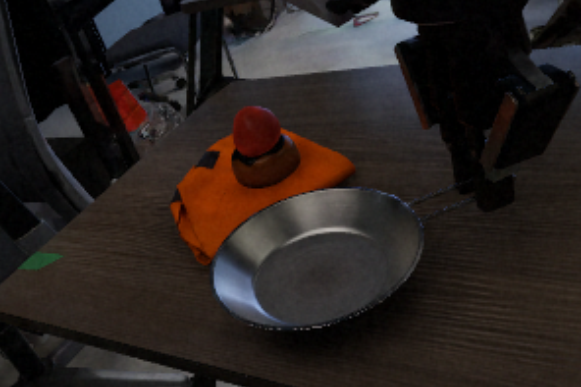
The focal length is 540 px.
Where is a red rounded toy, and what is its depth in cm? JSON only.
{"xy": [260, 136], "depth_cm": 45.5}
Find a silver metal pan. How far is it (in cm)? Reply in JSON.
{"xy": [368, 244], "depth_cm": 36.6}
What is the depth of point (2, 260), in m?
0.92
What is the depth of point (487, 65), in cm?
27.3
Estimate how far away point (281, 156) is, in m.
0.47
